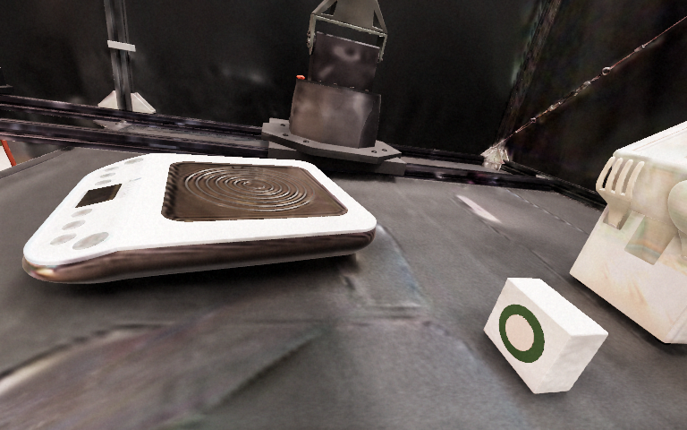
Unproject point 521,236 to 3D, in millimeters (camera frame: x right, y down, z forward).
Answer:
(187, 23, 303)

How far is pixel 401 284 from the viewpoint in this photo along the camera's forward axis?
19.0cm

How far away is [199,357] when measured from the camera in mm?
120

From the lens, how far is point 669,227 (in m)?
0.176

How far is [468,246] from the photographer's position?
259 millimetres

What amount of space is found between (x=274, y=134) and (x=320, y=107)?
69mm

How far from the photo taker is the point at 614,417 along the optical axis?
0.126 meters

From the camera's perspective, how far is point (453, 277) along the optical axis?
20.9 cm

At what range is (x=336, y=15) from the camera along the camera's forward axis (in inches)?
14.26

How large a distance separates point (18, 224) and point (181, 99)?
395mm

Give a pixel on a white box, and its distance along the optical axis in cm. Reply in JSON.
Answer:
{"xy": [552, 326], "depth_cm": 12.3}

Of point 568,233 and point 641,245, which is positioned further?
point 568,233

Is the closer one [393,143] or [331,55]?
[331,55]

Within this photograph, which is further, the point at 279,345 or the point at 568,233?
the point at 568,233

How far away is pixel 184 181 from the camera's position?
0.653ft

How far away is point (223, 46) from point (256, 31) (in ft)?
0.203

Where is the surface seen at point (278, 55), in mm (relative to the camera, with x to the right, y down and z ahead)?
(-119, -294, 533)

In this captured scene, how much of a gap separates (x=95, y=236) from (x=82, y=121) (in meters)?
0.514
